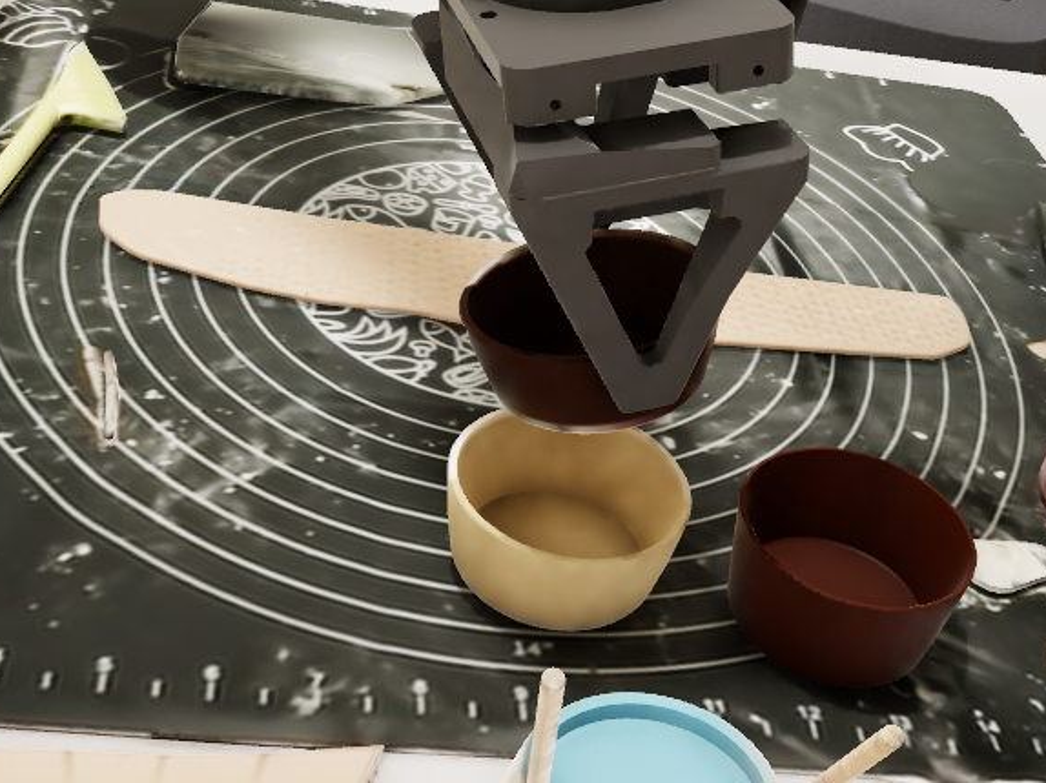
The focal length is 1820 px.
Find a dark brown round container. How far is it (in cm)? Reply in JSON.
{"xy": [820, 539], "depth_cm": 51.4}
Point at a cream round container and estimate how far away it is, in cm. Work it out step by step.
Position in the image: (545, 523)
Edge pixels: (448, 507), (677, 541)
Apparent size = √((677 - 448)² + (541 - 507)²) = 232 px
Physical size ≈ 5.9 cm
Depth = focal length · physical size / apparent size = 1820 · 5.9 / 232 = 46.3 cm
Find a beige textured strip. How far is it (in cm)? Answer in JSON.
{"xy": [288, 250], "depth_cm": 58.8}
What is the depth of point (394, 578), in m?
0.476
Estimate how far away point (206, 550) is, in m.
0.471
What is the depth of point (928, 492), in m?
0.497
